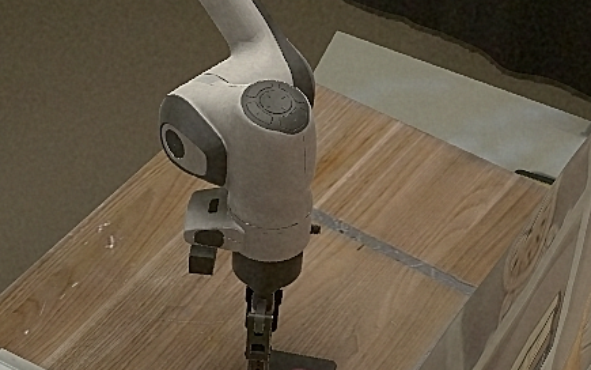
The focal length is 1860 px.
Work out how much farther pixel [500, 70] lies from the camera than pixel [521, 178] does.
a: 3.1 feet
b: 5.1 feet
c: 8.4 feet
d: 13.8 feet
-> b: 5.1 feet
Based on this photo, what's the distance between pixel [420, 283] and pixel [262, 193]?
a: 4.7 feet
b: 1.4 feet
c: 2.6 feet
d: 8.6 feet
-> b: 1.4 feet
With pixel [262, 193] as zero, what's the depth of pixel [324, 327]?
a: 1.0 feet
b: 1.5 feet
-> a: 1.0 feet
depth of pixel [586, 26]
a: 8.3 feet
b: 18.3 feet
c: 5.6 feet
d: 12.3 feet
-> d: 12.3 feet
